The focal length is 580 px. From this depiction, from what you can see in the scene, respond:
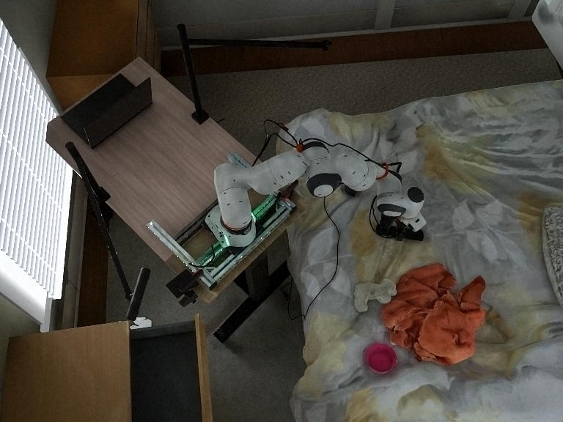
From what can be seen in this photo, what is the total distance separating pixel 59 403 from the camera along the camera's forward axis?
2203mm

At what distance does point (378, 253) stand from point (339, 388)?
1.962 ft

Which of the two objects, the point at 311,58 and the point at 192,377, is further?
the point at 311,58

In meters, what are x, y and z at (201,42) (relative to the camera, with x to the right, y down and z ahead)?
(-0.310, -0.652, 2.241)

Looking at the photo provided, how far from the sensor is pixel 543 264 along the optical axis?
8.260 feet

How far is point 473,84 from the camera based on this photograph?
12.324 feet

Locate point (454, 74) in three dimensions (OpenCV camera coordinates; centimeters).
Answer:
(113.2, -89.3, 379.3)

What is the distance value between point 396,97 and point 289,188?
1563 mm

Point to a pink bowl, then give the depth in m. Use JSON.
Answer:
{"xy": [386, 358], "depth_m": 2.325}

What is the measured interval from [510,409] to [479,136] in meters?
1.25

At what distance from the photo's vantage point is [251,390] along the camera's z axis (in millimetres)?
2948

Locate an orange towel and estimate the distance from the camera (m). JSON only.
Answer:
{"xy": [435, 341], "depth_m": 2.254}

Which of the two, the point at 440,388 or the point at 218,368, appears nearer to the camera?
the point at 440,388

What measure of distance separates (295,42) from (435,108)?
93.8 centimetres

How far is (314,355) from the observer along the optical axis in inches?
94.14

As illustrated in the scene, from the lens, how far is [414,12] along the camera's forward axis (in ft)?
12.62

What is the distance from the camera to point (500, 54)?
3860 millimetres

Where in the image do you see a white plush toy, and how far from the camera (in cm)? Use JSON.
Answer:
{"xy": [372, 293], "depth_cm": 235.9}

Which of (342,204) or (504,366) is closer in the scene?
(504,366)

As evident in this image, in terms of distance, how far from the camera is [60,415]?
7.161 feet
